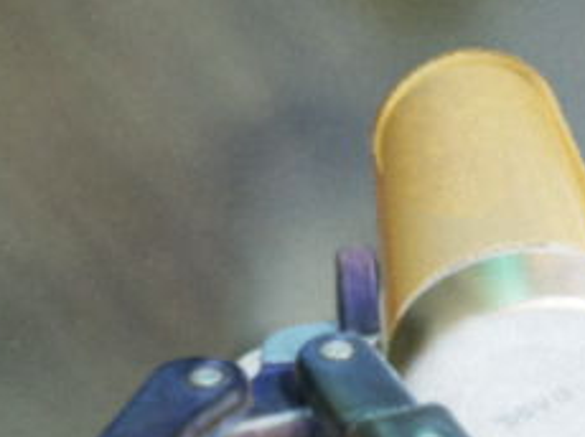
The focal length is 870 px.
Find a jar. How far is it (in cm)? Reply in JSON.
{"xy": [494, 184], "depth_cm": 15.0}
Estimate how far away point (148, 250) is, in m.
0.283
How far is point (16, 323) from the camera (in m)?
0.306
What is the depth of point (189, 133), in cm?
25.4
